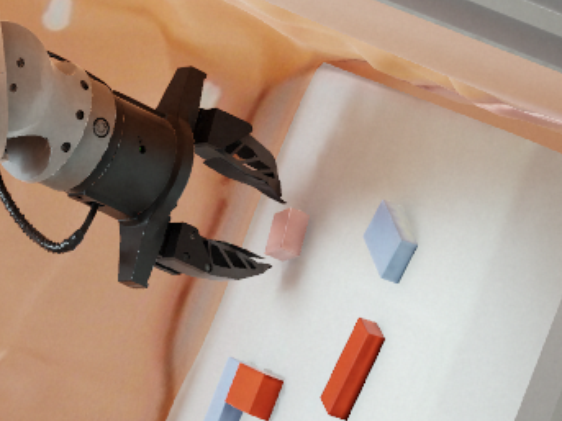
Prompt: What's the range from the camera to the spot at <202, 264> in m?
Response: roughly 2.6 m

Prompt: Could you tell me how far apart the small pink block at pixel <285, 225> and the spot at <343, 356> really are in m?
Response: roughly 0.2 m

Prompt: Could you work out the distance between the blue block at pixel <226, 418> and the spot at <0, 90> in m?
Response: roughly 0.3 m

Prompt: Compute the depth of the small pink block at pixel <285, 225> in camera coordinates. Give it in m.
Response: roughly 2.6 m

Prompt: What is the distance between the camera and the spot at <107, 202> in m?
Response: roughly 2.6 m

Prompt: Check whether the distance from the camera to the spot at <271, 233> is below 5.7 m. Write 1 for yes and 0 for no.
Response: 1

